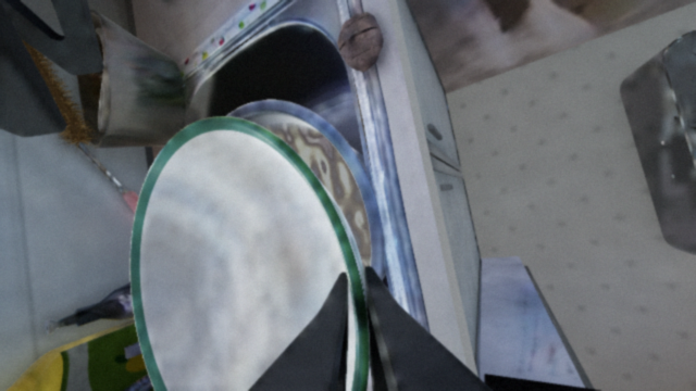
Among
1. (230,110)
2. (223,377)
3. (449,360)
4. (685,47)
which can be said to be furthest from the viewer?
(685,47)

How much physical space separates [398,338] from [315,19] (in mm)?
319

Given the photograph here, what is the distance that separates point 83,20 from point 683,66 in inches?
36.25

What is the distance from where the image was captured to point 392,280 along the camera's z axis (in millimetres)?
241

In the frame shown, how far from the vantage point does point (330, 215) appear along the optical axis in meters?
0.09

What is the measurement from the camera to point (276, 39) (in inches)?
12.96

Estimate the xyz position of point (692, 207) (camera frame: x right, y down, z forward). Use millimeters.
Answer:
(753, 27, 537)

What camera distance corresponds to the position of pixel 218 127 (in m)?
0.12

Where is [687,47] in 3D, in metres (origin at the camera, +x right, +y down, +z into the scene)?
(0.696, -0.304, 0.503)

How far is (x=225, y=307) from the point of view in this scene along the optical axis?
0.636ft

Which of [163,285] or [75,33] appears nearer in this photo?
[75,33]

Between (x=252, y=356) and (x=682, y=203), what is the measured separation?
0.92 metres

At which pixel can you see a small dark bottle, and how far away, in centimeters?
(113,311), 34.0 centimeters

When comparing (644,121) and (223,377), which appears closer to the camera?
(223,377)

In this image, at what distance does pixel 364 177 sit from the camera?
0.25 meters

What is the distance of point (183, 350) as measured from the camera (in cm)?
17.3

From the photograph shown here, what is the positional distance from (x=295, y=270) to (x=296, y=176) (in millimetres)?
81

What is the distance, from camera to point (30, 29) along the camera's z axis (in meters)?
0.10
